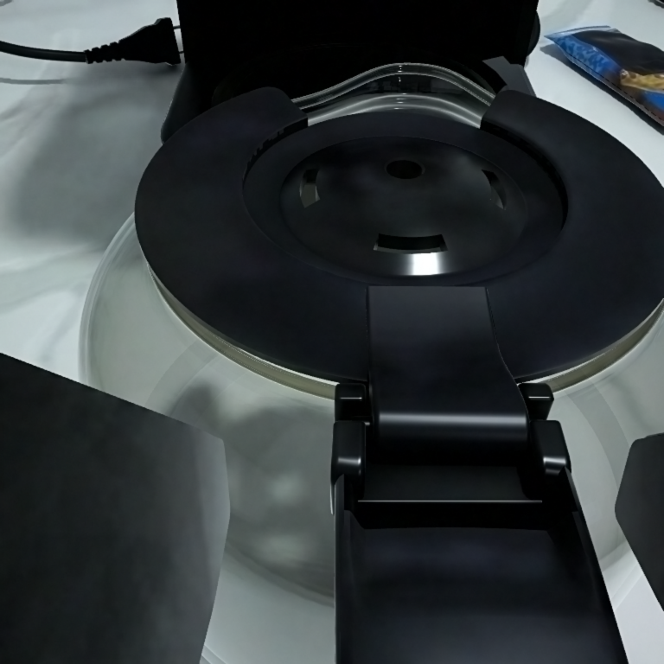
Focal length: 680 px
<question>distance from camera to the black power cord at (160, 43)?</question>
<answer>37.0cm</answer>
<question>Guess how far the blue packet at (630, 69) is from the lens.</question>
<answer>35.9cm</answer>
<question>dist the black power cord at (160, 43) to the blue packet at (630, 69)?</question>
<answer>25.2cm</answer>
<question>Work out how far the surface at (9, 10) is from the camera's viewpoint.</question>
<answer>44.2cm</answer>
<question>How far does the camera sit from the surface at (527, 164)?</question>
<answer>12.8cm</answer>
<question>Of the two, the surface at (641, 555) and the surface at (23, 369), which is closest to the camera?</question>
<answer>the surface at (23, 369)</answer>
<question>Report the depth value at the surface at (416, 229).</question>
<answer>10.9cm</answer>
